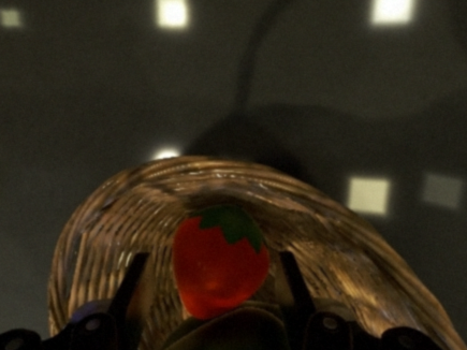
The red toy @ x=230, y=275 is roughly 4.2 cm across.
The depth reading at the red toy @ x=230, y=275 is 11.5 cm.
